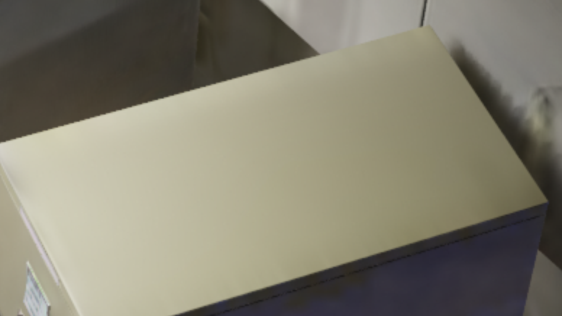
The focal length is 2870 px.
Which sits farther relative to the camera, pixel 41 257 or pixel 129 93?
pixel 129 93

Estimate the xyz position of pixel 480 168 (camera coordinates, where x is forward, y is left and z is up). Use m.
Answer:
(4.166, -0.288, -0.016)

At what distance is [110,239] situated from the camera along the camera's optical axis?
401.7 centimetres

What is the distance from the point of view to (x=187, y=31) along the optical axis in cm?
491.7

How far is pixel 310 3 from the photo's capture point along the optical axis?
4684 millimetres

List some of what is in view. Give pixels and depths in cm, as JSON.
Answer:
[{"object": "paper note", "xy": [31, 294], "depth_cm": 411.4}]

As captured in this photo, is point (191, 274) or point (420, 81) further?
point (420, 81)

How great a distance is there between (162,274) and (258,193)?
0.208m

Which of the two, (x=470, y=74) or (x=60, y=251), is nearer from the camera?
(x=60, y=251)

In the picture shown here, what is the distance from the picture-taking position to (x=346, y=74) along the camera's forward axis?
14.014 feet

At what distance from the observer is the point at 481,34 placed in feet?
14.249

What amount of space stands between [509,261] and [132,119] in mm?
587

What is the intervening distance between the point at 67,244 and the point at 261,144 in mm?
343

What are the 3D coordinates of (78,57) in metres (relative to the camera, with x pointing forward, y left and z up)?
(4.738, 0.333, 0.166)

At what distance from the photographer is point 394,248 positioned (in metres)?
4.051

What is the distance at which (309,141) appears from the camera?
13.696 feet

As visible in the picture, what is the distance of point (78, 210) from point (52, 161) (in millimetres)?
100

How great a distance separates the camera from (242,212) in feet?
13.360
